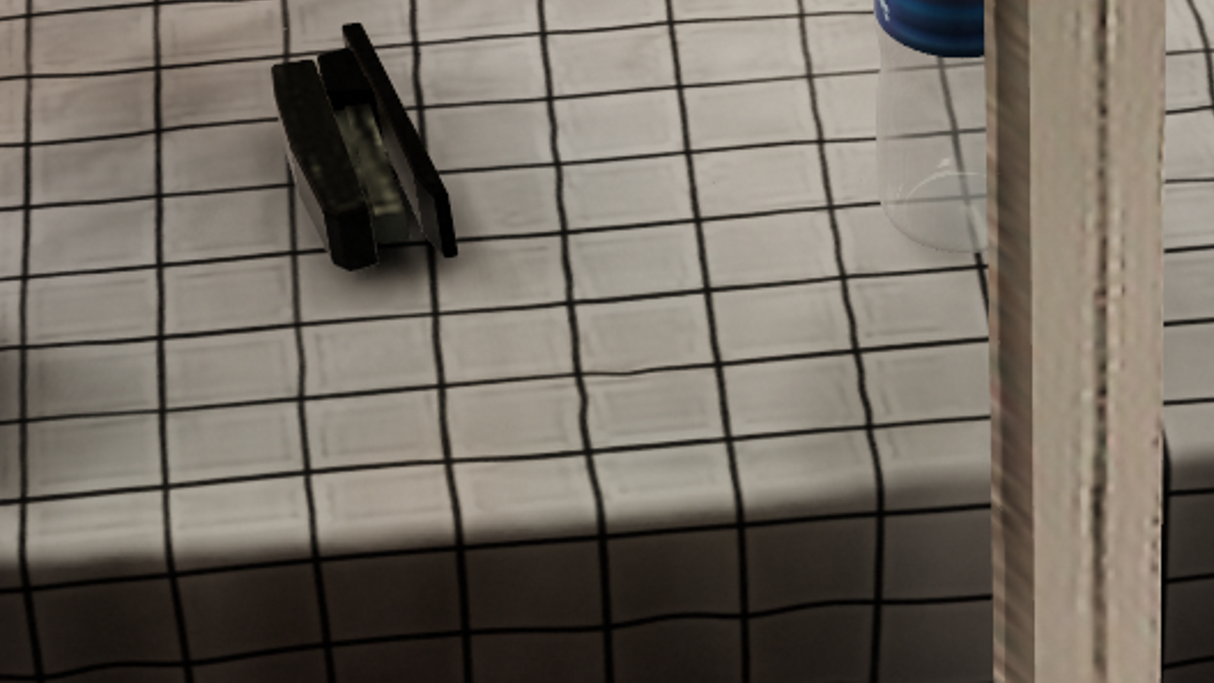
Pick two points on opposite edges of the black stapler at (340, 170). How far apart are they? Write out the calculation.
Actual span ≈ 4.8 cm
Endpoints: (299, 191), (416, 132)
Span in pixels = √((416 - 299)² + (191 - 132)²) = 131 px
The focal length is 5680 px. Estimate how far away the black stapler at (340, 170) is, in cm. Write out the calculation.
Depth = focal length × actual span / span in pixels = 5680 × 4.8 / 131 = 208.1 cm
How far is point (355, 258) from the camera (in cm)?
200.3
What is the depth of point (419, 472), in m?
1.924
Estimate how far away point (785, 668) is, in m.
1.948
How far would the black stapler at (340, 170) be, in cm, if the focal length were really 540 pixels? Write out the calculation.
Depth = focal length × actual span / span in pixels = 540 × 4.8 / 131 = 19.8 cm
